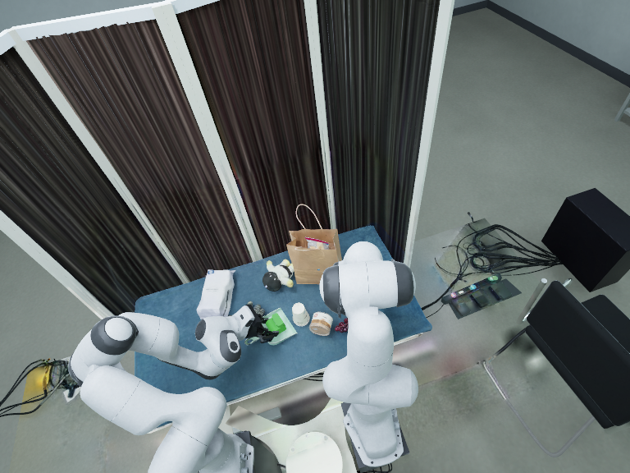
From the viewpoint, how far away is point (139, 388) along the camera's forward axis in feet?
3.03

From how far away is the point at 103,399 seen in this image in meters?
0.88

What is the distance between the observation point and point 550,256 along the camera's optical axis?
7.922 ft

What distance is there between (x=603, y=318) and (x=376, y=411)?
1.27 m

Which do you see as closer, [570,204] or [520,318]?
[520,318]

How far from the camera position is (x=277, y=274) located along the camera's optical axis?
1.63m

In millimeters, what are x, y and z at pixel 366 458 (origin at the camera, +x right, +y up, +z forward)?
(164, -710, 1191)

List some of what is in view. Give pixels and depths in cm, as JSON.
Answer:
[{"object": "white cup", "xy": [298, 312], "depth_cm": 147.8}, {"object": "white tissue pack", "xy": [213, 298], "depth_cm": 154.4}, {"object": "brown paper bag", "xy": [317, 258], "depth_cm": 149.1}]

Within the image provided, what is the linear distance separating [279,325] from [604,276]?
189.6 centimetres

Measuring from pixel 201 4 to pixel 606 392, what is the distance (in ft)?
5.92

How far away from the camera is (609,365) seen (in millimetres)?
1219

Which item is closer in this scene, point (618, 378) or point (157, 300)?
point (618, 378)

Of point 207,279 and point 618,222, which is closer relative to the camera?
point 207,279

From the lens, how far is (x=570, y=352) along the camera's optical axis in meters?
1.38

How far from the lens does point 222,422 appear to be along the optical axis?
6.507ft

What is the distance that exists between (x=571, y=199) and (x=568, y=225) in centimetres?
16.2

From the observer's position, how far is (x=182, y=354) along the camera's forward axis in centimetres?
122.5

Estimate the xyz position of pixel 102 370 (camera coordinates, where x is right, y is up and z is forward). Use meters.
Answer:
(-0.519, -0.327, 0.908)
